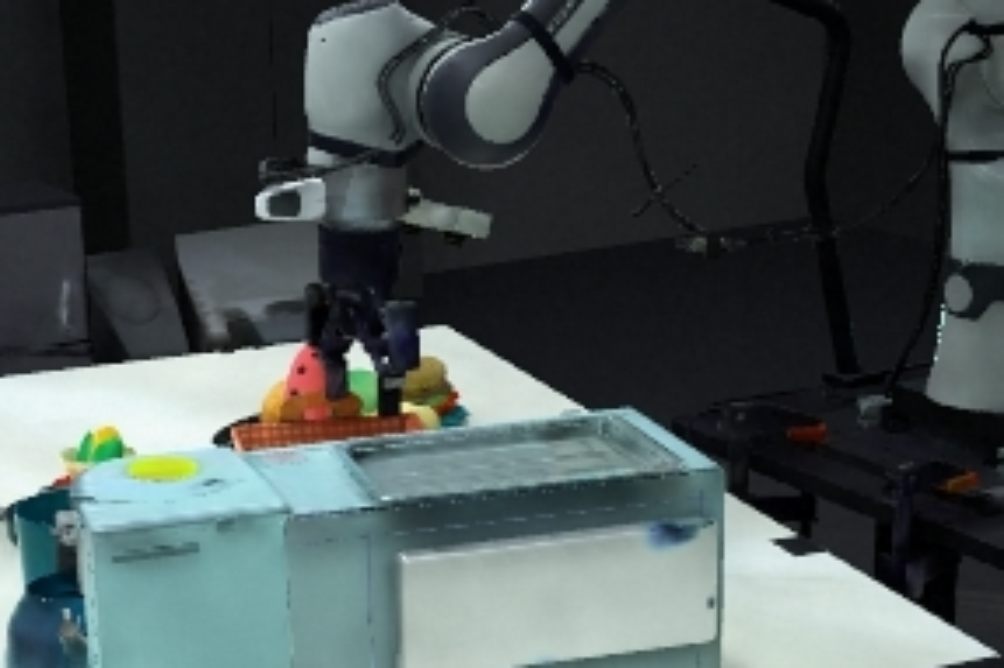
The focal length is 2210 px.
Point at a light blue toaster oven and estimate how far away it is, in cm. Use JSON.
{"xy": [197, 624], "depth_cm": 152.0}
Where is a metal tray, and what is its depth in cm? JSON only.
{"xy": [589, 449], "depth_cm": 164.8}
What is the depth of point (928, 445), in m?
2.184
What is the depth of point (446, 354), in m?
2.749
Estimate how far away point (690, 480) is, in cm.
155.6
